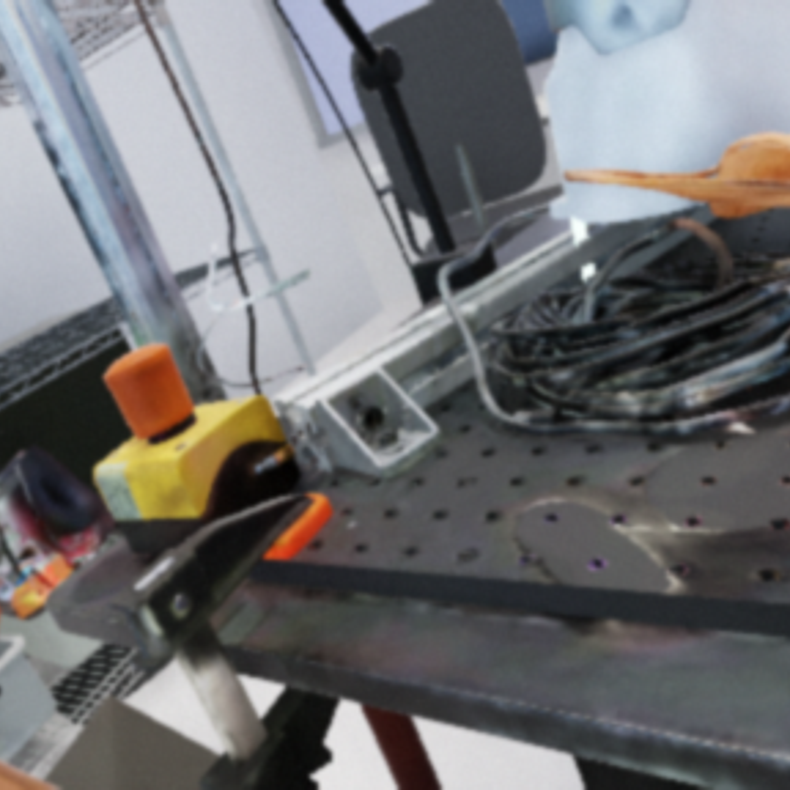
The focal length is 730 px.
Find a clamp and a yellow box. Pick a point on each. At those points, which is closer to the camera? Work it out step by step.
Clamp: at (179, 607), depth ≈ 27.2 cm
Yellow box: at (176, 500), depth ≈ 36.5 cm
Comparison: 27.2 < 36.5
Closer: clamp
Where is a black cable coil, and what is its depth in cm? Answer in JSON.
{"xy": [678, 316], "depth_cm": 30.4}
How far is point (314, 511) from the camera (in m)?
0.328
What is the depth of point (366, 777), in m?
1.155
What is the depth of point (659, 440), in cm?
29.9
